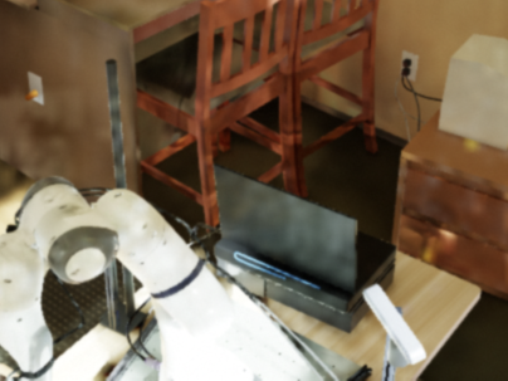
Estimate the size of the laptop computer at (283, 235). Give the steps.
Real size ≈ 40.8 cm
Edges: (219, 208), (377, 277)
Apparent size = √((377 - 219)² + (277 - 208)²) = 172 px
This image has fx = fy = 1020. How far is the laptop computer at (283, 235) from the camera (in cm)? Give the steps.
Distance = focal length · real size / apparent size = 1020 · 40.8 / 172 = 242.0 cm
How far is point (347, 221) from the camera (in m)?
2.20
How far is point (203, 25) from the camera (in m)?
3.22
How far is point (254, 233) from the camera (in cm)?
242.1
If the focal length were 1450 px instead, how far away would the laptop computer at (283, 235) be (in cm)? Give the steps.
Distance = focal length · real size / apparent size = 1450 · 40.8 / 172 = 344.0 cm
